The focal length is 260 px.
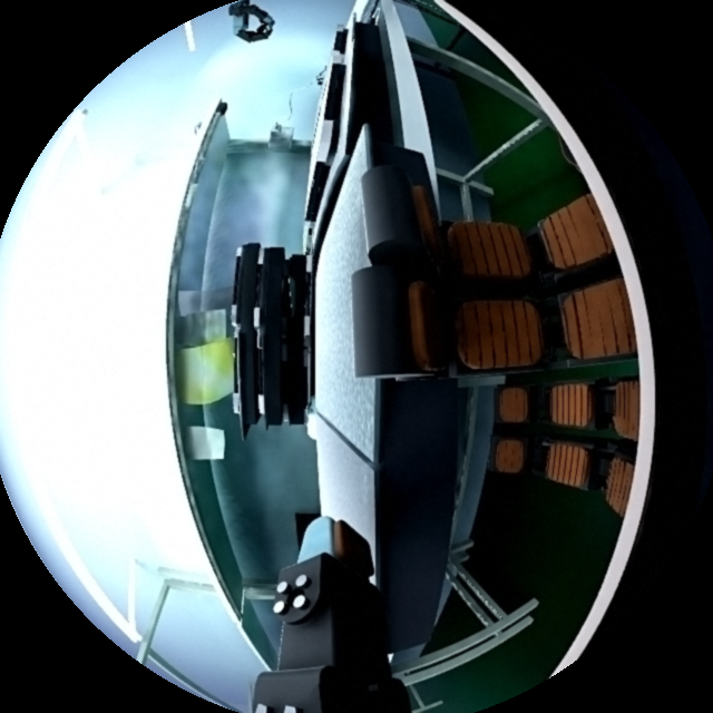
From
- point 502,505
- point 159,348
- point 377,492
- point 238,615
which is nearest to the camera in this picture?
point 377,492

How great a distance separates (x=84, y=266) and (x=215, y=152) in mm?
674

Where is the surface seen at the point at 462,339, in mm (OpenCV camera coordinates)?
(26, -4, 60)

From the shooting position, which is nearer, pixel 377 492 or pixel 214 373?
pixel 377 492

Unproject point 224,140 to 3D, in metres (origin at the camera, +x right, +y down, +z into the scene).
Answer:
(-0.464, -0.757, 0.599)

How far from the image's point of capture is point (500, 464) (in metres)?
0.112

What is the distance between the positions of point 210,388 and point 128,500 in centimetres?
77.4

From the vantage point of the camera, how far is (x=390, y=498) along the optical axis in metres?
0.103

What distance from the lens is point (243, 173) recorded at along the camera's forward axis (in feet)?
2.286

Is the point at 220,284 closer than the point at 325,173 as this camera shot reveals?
No

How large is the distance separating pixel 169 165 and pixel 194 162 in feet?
1.314

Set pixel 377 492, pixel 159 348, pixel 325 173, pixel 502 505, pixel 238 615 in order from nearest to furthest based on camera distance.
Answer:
pixel 377 492 < pixel 325 173 < pixel 159 348 < pixel 238 615 < pixel 502 505

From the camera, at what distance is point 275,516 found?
0.792 m

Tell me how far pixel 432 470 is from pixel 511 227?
10.5 cm

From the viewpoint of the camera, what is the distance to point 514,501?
809mm

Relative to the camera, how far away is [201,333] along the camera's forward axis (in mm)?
533

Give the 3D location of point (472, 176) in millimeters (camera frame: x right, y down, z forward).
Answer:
(477, -738, 806)

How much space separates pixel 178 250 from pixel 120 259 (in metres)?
0.450

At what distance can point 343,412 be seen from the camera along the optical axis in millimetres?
165

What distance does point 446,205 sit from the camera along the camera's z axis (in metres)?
0.892

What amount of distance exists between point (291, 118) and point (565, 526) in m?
1.844

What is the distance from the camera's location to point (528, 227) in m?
0.756
